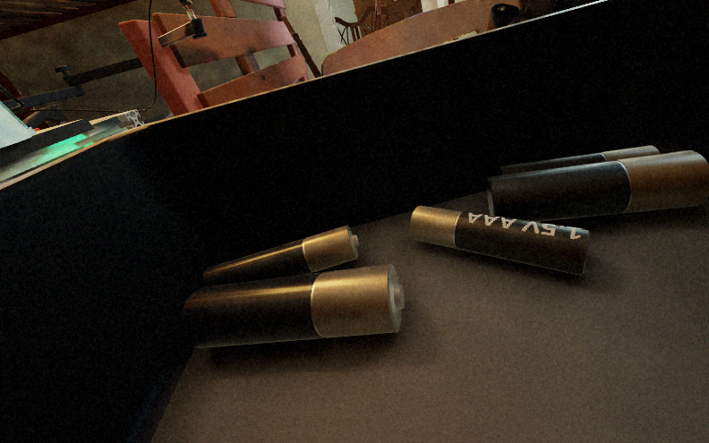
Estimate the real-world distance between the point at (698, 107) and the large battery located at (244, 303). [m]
0.123
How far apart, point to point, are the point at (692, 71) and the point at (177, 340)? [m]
0.150
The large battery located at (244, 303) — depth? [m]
0.067
